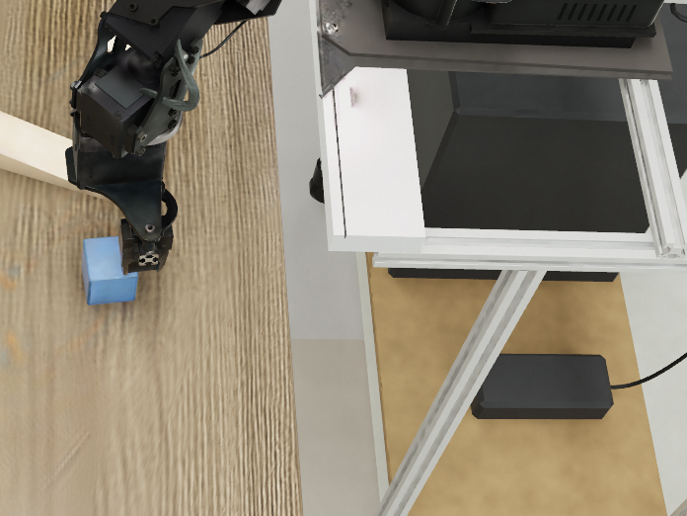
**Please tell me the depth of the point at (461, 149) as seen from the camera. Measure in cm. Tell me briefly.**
It's 141.1 centimetres away.

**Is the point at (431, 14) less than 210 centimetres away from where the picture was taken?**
yes

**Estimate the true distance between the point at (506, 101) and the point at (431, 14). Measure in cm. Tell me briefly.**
roughly 34.3 centimetres

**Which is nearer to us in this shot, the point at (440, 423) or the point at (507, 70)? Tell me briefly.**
It's the point at (507, 70).

